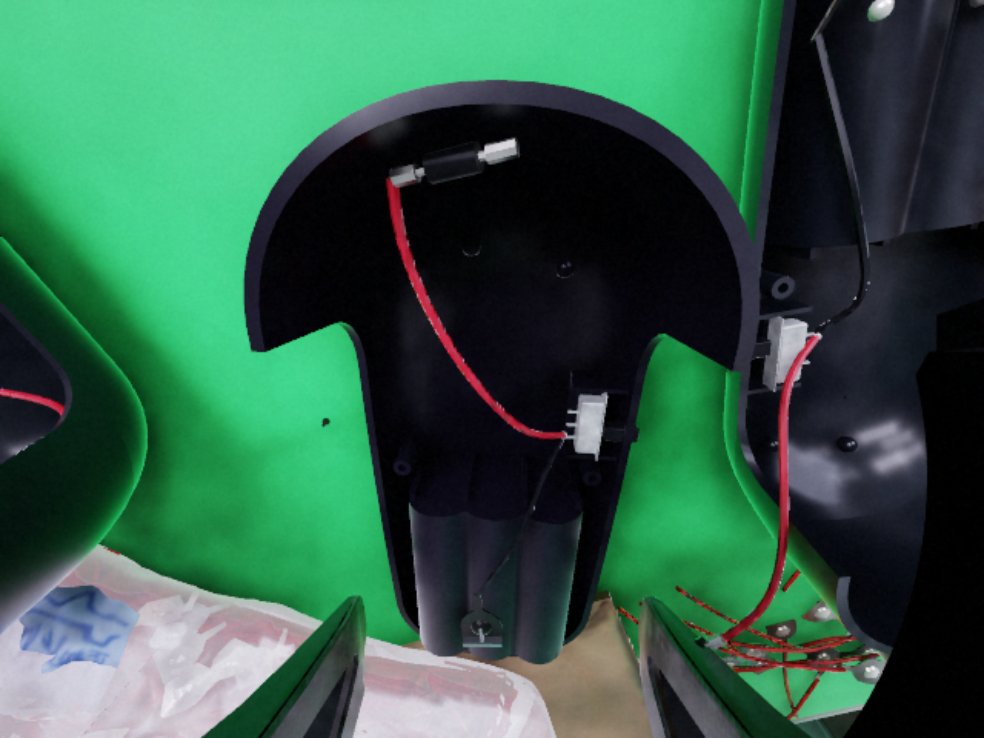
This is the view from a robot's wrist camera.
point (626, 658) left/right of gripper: right
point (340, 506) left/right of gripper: left
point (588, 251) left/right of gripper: right
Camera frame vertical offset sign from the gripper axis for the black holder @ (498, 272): up
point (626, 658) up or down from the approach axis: down
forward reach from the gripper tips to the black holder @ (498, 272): 0.02 metres
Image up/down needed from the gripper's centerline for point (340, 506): up
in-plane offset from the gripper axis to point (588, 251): 0.02 metres to the right and 0.09 metres up
